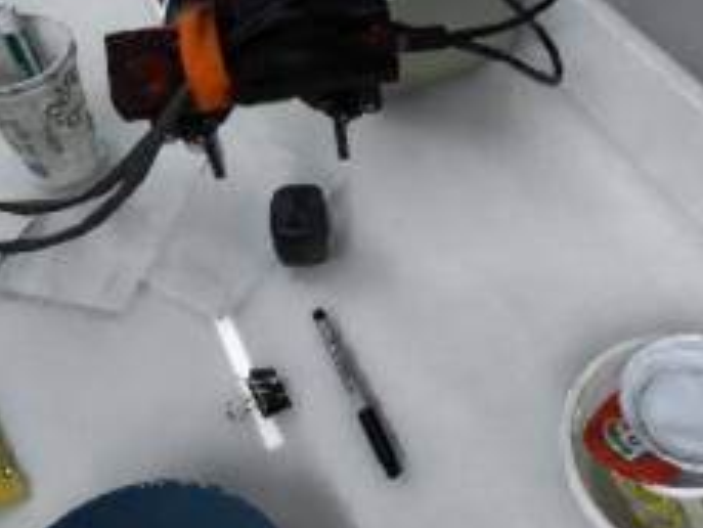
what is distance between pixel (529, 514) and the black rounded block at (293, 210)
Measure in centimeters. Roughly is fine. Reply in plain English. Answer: About 27 centimeters, straight-line.
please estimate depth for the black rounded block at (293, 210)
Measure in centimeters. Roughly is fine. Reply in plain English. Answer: 62 centimeters, roughly.
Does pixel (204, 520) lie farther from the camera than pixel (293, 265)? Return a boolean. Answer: false
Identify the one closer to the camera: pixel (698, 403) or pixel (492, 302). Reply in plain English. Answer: That would be pixel (698, 403).
